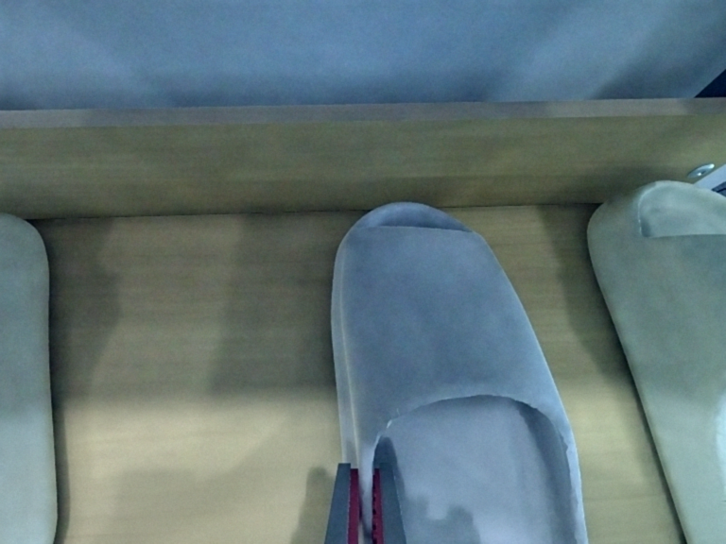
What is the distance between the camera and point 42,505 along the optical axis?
125 millimetres

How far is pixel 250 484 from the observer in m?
0.14

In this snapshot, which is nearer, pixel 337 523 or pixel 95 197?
pixel 337 523

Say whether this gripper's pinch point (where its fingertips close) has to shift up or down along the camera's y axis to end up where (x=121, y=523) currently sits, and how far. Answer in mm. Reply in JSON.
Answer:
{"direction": "down", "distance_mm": 41}

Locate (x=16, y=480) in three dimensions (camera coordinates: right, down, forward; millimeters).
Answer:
(-162, 97, 123)

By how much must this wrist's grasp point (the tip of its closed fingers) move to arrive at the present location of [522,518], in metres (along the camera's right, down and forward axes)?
(0.065, 0.018, 0.009)

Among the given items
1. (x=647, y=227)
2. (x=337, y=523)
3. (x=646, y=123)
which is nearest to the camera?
(x=337, y=523)

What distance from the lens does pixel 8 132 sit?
14.2 cm

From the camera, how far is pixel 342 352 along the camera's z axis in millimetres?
132

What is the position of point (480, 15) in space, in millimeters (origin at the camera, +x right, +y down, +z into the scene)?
(67, -147, 151)

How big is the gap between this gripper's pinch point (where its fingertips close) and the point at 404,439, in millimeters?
28

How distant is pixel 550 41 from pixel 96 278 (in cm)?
34.0

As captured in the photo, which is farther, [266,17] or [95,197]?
[95,197]

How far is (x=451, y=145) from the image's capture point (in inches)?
6.34

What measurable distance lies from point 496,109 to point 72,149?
0.25 m

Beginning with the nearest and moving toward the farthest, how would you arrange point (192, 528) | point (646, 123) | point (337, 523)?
point (337, 523), point (192, 528), point (646, 123)

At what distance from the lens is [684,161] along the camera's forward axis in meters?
0.18

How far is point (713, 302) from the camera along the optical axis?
0.13 meters

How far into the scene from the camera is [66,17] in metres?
0.15

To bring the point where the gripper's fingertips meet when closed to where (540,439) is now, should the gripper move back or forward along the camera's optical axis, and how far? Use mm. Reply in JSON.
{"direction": "forward", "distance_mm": 18}

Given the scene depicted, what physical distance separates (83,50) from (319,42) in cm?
14.4

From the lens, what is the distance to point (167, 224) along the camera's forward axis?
207mm

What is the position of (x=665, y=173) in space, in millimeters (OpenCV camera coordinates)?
(218, -71, 189)

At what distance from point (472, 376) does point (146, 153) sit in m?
0.21

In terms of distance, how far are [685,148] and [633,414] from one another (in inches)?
6.72

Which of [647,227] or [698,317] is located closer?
[698,317]

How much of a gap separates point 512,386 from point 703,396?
0.13 meters
